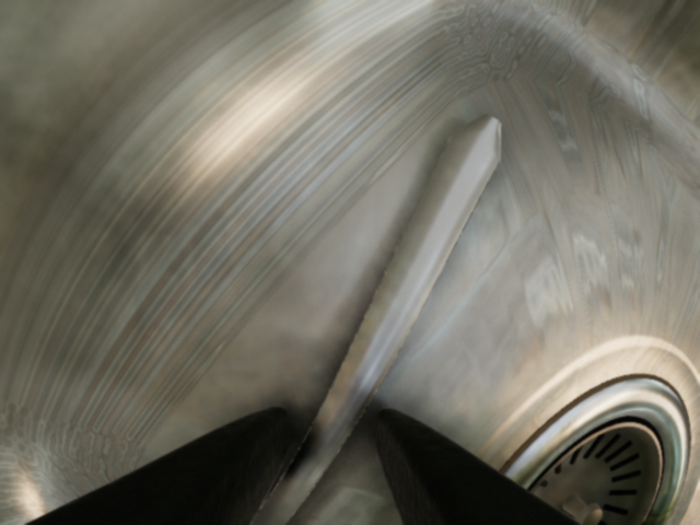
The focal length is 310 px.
Which lies at the greater depth: the point at [451, 119] or the point at [263, 3]?
Answer:
The point at [451, 119]
What distance separates the silver utensil located at [388, 307] from the camera?
Answer:
Around 6.9 cm
Depth reading at the point at [11, 321]?
Answer:
Around 4.7 cm
Say the depth of the point at [137, 271].
Answer:
Around 7.1 cm
the depth at the point at [170, 172]?
Answer:
Around 6.7 cm
At what distance from the camera does the point at [375, 267] appear?
Answer:
Around 7.8 cm
How far are the silver utensil located at [388, 307] and the point at [451, 119] from each other?
Answer:
Around 6.2 cm
From this vantage point, how far off is the point at [394, 168]?
Answer:
Around 8.3 cm
